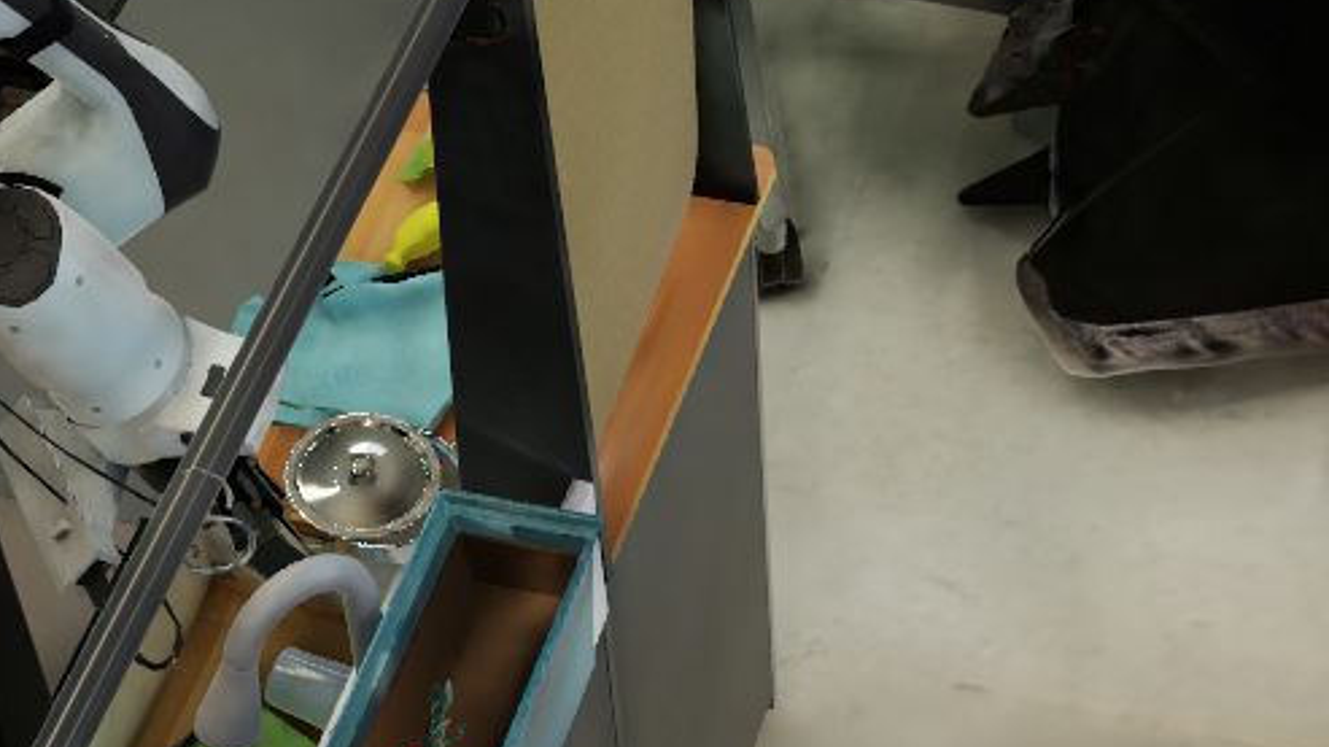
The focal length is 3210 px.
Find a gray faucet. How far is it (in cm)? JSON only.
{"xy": [219, 718], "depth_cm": 175.4}
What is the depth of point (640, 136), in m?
1.980
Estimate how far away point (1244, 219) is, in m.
2.711
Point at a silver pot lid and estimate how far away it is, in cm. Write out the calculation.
Location: (354, 484)
Edge pixels: (283, 475), (442, 475)
Apparent size = 442 − 283 = 159 px
Physical size ≈ 10.0 cm
Depth = focal length × physical size ÷ apparent size = 3210 × 10.0 ÷ 159 = 201.9 cm
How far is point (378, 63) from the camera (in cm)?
316.3
